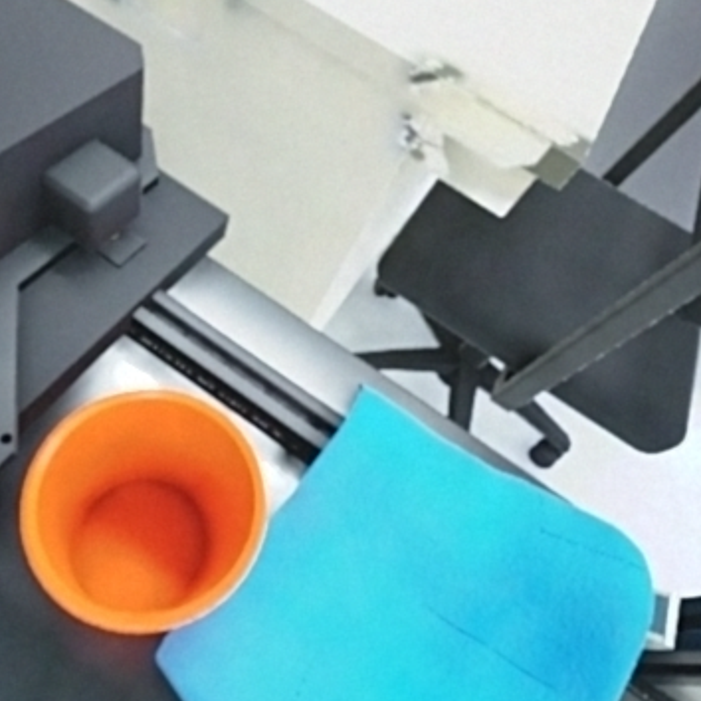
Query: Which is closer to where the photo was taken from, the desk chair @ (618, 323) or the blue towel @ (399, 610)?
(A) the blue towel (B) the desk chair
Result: (A) the blue towel
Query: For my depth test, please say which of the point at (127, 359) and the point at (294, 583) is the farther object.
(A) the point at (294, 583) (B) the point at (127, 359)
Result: (B) the point at (127, 359)
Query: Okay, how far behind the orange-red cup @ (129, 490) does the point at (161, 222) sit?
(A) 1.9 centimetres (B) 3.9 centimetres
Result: (B) 3.9 centimetres
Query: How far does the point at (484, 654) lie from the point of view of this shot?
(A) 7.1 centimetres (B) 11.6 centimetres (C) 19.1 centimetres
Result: (C) 19.1 centimetres
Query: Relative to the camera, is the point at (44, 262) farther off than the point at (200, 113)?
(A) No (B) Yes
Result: (A) No
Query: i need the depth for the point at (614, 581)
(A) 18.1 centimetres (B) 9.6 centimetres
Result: (A) 18.1 centimetres
